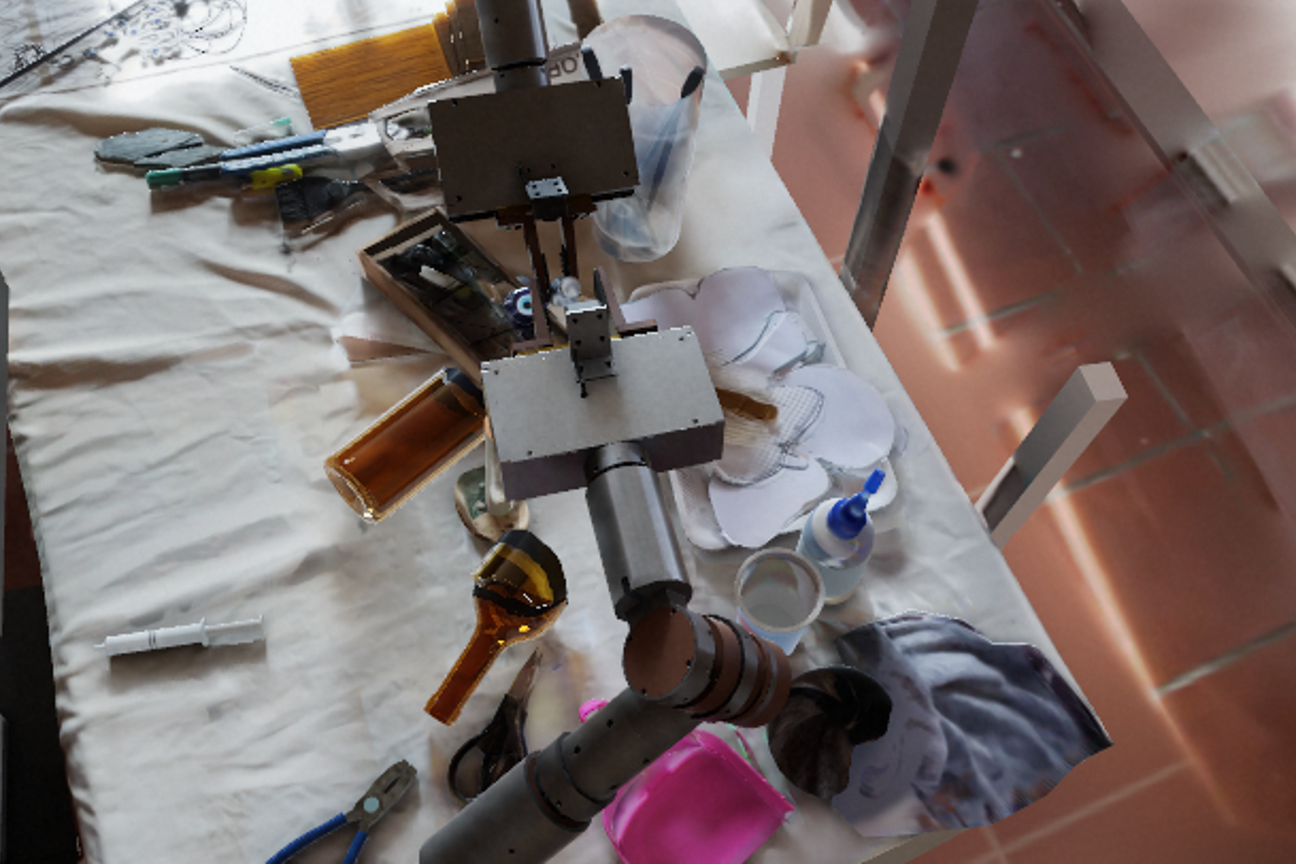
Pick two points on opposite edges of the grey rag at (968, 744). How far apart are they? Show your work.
True size ≈ 17.3 cm
Edges: (968, 624), (968, 827)
Size in pixels = 827 − 624 = 203 px
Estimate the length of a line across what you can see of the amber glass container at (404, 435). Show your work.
True size ≈ 7.5 cm
Edges: (385, 410), (437, 478)
Size in pixels = √((437 − 385)² + (478 − 410)²) = 86 px
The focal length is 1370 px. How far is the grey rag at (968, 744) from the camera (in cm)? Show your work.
Distance from the camera = focal length × true size / size in pixels = 1370 × 17.3 / 203 = 116.8 cm
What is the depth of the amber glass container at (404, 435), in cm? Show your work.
Distance from the camera = focal length × true size / size in pixels = 1370 × 7.5 / 86 = 119.5 cm
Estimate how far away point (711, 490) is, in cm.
125.0
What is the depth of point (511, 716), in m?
1.129
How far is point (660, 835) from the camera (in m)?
1.095
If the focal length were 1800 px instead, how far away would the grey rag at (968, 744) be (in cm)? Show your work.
Distance from the camera = focal length × true size / size in pixels = 1800 × 17.3 / 203 = 153.4 cm
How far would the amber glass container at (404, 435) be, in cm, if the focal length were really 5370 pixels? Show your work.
Distance from the camera = focal length × true size / size in pixels = 5370 × 7.5 / 86 = 468.3 cm
